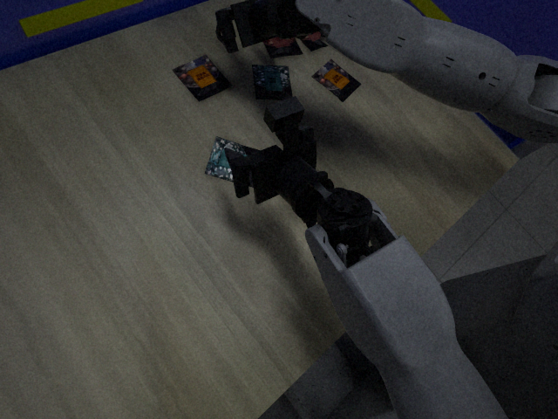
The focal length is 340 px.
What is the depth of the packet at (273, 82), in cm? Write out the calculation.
Real span ≈ 7.9 cm
Opposite edges: (253, 82), (290, 82)
Apparent span = 290 − 253 = 37 px
Distance from the camera = focal length × real span / apparent span = 340 × 7.9 / 37 = 72.6 cm
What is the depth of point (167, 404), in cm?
46.8
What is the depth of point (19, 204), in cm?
52.0
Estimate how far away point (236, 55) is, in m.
0.726
